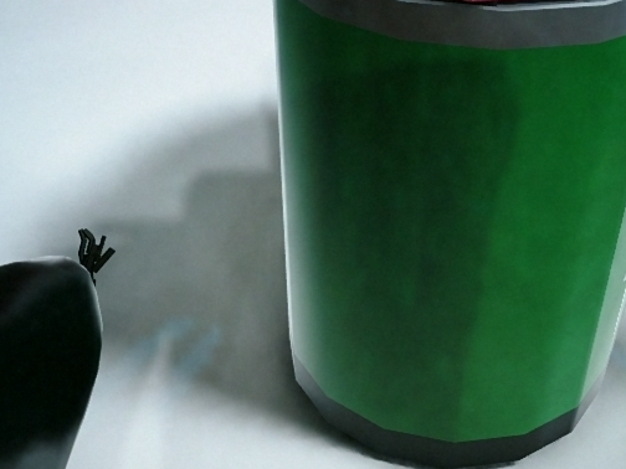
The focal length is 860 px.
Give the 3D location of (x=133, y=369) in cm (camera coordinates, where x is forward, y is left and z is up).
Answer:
(16.6, 3.4, -2.6)

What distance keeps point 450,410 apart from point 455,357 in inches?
0.45

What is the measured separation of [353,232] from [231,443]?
0.166ft

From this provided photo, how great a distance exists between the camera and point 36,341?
0.285 feet

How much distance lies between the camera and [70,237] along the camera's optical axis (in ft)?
0.65

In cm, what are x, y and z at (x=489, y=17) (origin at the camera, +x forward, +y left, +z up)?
(9.6, -2.0, 2.4)

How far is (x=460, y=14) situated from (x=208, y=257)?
10.8cm

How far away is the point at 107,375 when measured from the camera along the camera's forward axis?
0.541ft

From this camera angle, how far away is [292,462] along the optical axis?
14.8 centimetres

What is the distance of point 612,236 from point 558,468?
46 mm

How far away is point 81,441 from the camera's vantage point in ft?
0.50

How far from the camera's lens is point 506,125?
10.4 centimetres

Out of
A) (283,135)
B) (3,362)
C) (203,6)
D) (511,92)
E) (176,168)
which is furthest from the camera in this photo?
(203,6)

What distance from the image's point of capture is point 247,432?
15.3cm

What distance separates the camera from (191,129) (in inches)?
9.33

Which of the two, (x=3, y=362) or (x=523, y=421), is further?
(x=523, y=421)

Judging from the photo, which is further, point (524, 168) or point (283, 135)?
point (283, 135)

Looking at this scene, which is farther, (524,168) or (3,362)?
(524,168)

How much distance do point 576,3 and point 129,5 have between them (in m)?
0.24

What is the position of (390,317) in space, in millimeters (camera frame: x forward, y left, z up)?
(127, -11, -12)

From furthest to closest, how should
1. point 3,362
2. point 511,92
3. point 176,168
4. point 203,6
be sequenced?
1. point 203,6
2. point 176,168
3. point 511,92
4. point 3,362

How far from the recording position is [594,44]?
98 millimetres
